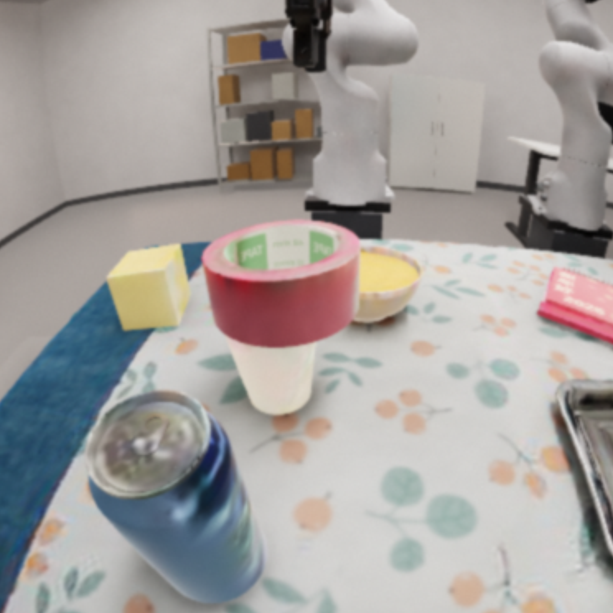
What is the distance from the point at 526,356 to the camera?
33.6cm

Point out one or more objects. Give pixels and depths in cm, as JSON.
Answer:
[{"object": "yellow block", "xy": [149, 304], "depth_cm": 40.4}, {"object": "bowl", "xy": [384, 304], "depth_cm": 36.0}, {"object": "red tape roll", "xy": [282, 285], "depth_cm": 21.4}, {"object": "blue drink can", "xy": [155, 488], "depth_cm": 12.0}]

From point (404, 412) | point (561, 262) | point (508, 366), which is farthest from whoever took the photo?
point (561, 262)

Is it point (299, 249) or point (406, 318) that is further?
point (406, 318)

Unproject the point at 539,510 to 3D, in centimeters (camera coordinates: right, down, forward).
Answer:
(15.4, 13.3, 19.7)

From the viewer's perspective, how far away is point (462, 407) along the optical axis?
28.8 centimetres

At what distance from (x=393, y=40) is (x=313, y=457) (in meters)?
0.68

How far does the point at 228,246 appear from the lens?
26.6 cm

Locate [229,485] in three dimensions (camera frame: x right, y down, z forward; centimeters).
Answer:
(-3.1, 6.9, 13.9)

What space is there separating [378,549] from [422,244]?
481mm

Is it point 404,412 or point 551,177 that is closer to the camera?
point 404,412

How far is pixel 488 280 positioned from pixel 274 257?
317mm

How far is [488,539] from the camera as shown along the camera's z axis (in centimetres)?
18.7

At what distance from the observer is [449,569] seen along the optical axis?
175 millimetres

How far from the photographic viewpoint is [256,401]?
295 millimetres

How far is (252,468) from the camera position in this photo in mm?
253

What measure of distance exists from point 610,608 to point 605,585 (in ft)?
0.05

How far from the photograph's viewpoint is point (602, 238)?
65.2 cm
